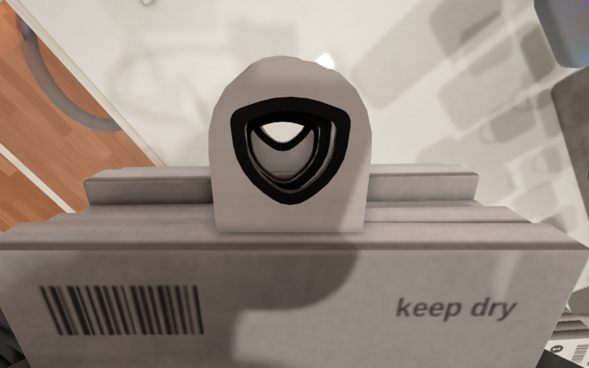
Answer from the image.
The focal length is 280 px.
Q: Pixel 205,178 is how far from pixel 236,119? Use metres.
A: Roughly 0.029 m.
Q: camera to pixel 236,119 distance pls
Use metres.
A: It's 0.038 m away.
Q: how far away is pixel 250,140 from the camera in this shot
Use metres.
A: It's about 0.055 m away.
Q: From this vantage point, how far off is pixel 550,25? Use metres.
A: Approximately 0.174 m.
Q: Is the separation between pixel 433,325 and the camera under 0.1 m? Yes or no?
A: yes
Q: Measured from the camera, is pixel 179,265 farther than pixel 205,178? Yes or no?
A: no
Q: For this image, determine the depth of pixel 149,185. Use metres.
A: It's 0.063 m away.
